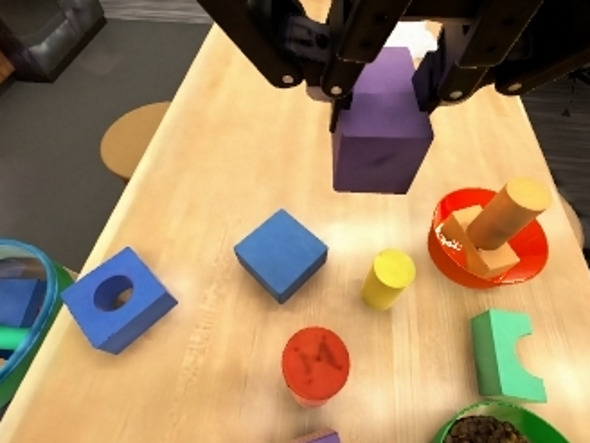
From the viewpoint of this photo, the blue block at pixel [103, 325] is 28.6cm away.
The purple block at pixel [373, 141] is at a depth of 12.4cm.
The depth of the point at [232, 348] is 30.7cm.
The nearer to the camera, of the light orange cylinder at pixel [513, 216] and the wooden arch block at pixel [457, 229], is the light orange cylinder.
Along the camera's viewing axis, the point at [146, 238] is 37.9cm out.
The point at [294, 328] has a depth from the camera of 31.6cm.
